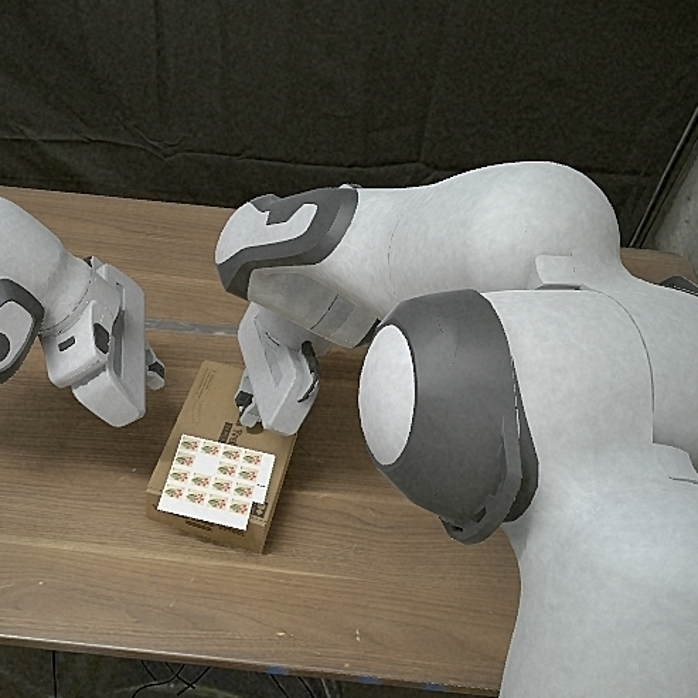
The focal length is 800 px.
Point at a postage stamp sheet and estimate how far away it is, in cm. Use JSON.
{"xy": [197, 484], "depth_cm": 90.2}
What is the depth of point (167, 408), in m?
1.06
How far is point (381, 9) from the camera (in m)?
1.05
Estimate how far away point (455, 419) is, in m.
0.34
